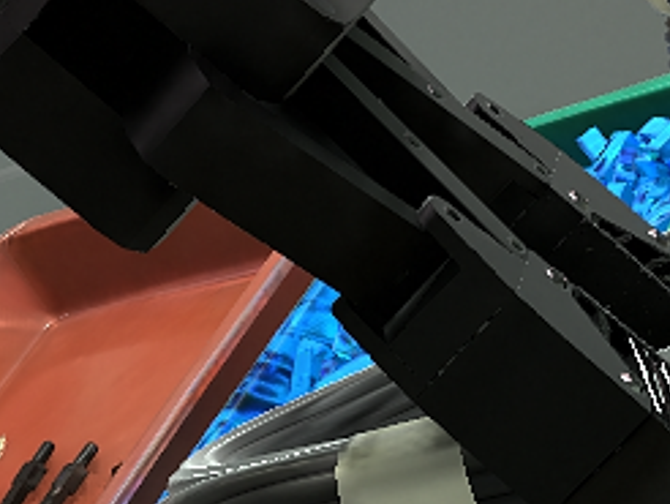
Question: I want to know how far point [181, 393] is from the camera. Answer in a sentence.
Answer: The z-distance from the camera to point [181, 393] is 46.8 inches.

Question: Which is closer to the camera if you compare point [200, 333] and point [488, 243]? Answer in a sentence.
Answer: In this photo, of point [200, 333] and point [488, 243], the one closer to the camera is point [488, 243].

Question: Measure point [306, 352] to point [415, 246], straight line. Answer in a sentence.
Answer: Measured point to point, point [306, 352] and point [415, 246] are 28.2 inches apart.

Question: From the camera, how far is point [461, 298]? Answer in a sentence.
Answer: In this image, the depth of point [461, 298] is roughly 18.9 inches.

Question: Please tell me whether point [216, 25] or point [306, 352] is farther from the camera. Answer in a sentence.
Answer: Of point [216, 25] and point [306, 352], the more distant from the viewpoint is point [306, 352].

Question: How far does the camera sit from point [415, 246]? Answer in a sentence.
Answer: Point [415, 246] appears at a camera distance of 19.0 inches.

